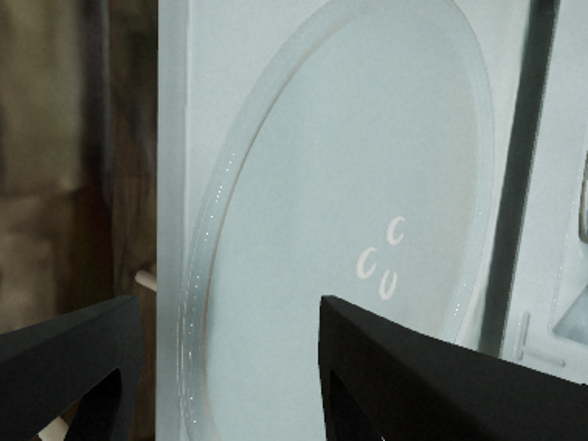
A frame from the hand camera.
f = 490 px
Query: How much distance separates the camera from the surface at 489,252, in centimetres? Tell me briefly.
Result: That's 39.5 cm.
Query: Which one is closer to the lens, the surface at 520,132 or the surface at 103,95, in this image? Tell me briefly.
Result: Pretty sure it's the surface at 520,132.
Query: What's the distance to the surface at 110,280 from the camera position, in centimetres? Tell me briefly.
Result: 100.7 cm, roughly.
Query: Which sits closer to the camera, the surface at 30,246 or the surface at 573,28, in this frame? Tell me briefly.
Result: The surface at 573,28.
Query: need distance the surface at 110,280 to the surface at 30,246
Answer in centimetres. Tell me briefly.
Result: Straight line: 19.2 cm.
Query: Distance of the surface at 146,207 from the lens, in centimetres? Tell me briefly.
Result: Close to 103.4 cm.
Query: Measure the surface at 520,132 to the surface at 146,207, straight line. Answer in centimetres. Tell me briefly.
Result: Best guess: 81.0 cm.
